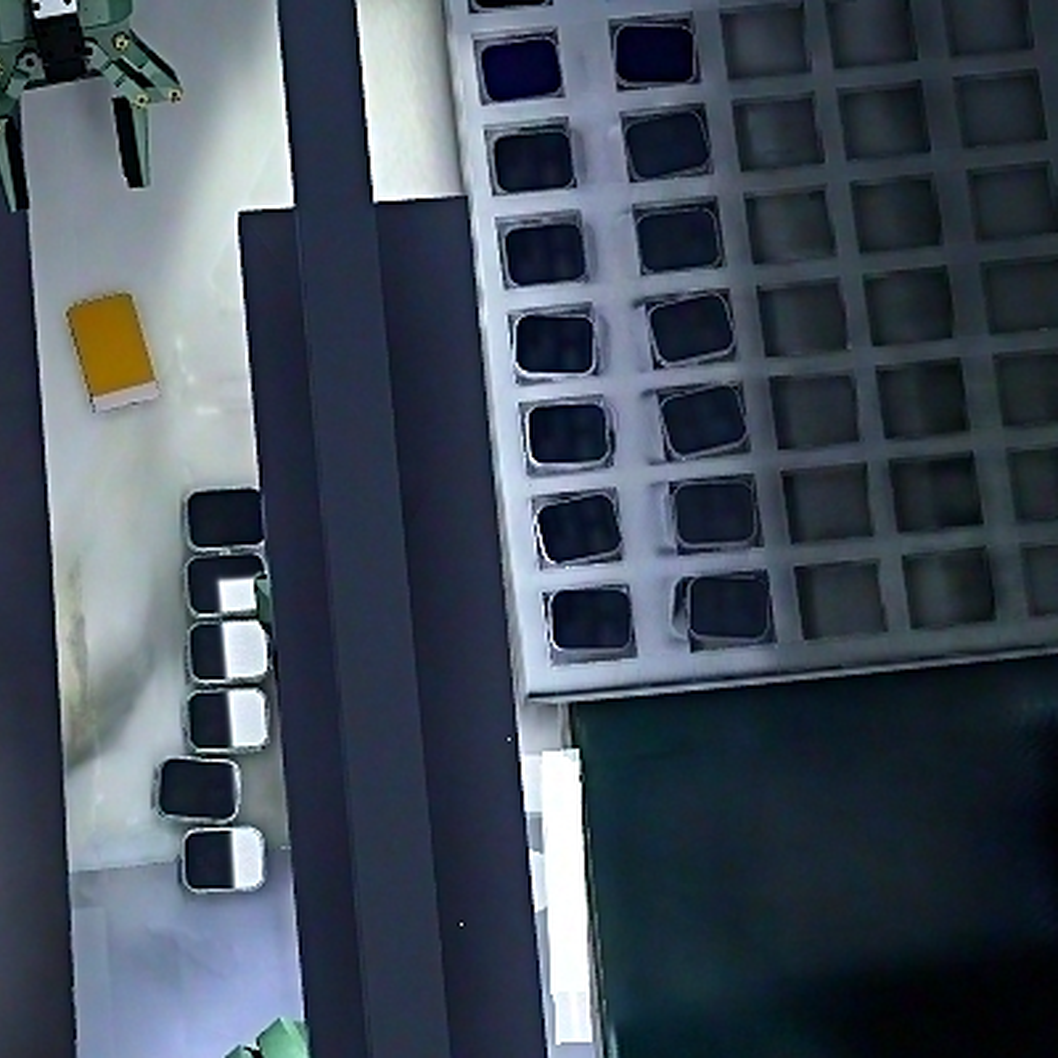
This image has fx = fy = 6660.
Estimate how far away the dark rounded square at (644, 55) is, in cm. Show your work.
True size ≈ 4.8 cm
Opposite edges: (613, 55), (695, 55)
Size in the image = 695 − 613 = 82 px
Distance from the camera = focal length × true size / size in the image = 6660 × 4.8 / 82 = 389.9 cm
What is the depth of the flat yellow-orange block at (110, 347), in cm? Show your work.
True size ≈ 6.6 cm
Opposite edges: (97, 299), (127, 404)
Size in the image = √((127 − 97)² + (404 − 299)²) = 109 px
Distance from the camera = focal length × true size / size in the image = 6660 × 6.6 / 109 = 403.3 cm
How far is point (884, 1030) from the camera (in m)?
3.814
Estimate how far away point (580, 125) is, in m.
3.863
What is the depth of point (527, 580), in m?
3.800
